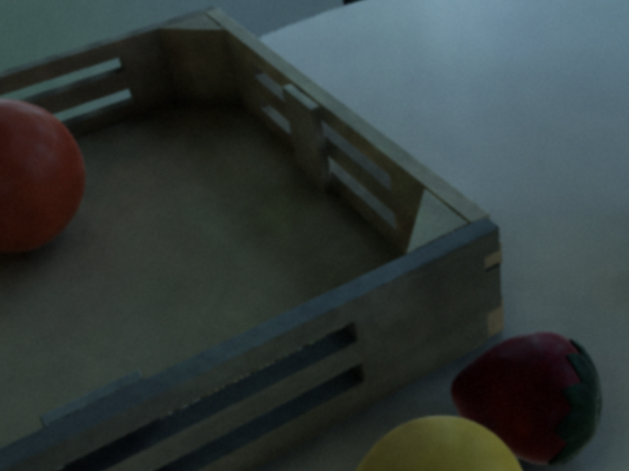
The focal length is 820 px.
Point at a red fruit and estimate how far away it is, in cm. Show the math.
Location: (505, 391)
Edges: (483, 353), (595, 434)
Apparent span = √((595 - 483)² + (434 - 353)²) = 138 px
Actual span ≈ 4.3 cm
Distance from the camera = focal length × actual span / apparent span = 820 × 4.3 / 138 = 25.6 cm
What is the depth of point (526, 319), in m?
0.33
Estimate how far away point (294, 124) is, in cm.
40.6
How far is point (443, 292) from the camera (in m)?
0.29
